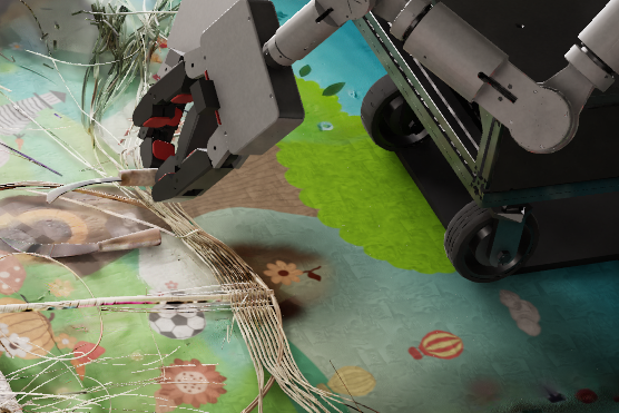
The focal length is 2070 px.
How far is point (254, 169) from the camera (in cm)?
321.9
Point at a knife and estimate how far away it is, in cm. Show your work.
Position in the image: (143, 242)
Endpoints: (14, 248), (161, 239)
Span in the image = √((161 − 14)² + (248 − 239)²) = 147 px
Physical span ≈ 21.3 cm
Depth = focal length × physical span / span in the image = 2070 × 21.3 / 147 = 299.9 cm
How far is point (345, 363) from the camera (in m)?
2.888
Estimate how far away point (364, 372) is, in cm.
287.8
